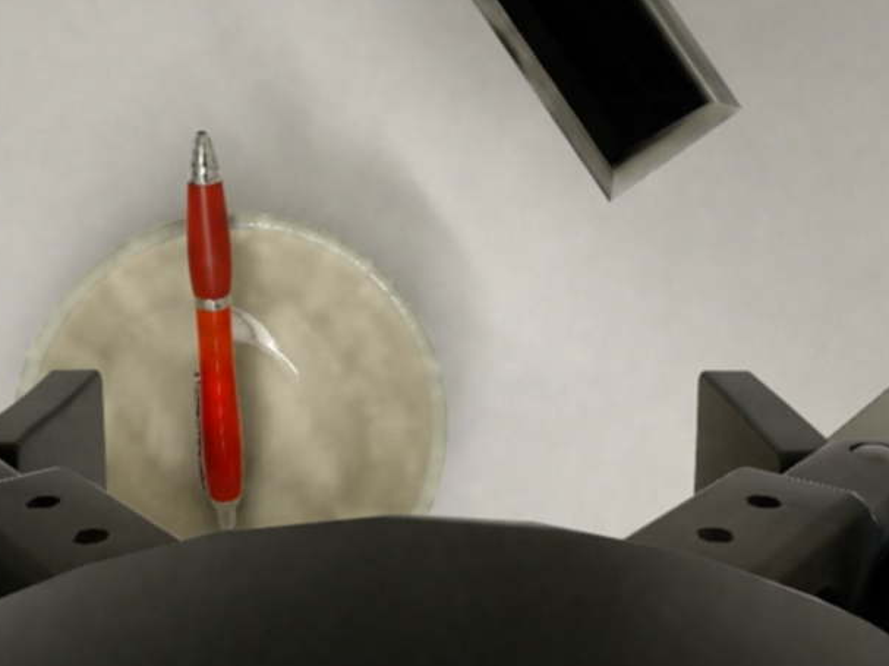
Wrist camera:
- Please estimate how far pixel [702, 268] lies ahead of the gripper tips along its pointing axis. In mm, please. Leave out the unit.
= 270
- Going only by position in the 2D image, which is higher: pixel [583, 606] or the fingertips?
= the fingertips
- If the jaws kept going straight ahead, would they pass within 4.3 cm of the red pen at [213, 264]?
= no
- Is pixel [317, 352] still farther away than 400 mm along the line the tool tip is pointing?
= no
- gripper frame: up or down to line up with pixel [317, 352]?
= down
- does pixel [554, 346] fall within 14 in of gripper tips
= yes
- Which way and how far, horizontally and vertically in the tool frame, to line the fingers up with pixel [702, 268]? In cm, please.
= right: 11.9, then down: 2.5
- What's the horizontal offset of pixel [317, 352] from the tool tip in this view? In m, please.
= left: 0.029
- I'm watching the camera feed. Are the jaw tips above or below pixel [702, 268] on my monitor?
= below
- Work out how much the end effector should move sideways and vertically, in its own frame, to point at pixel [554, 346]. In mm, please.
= right: 59, then down: 51
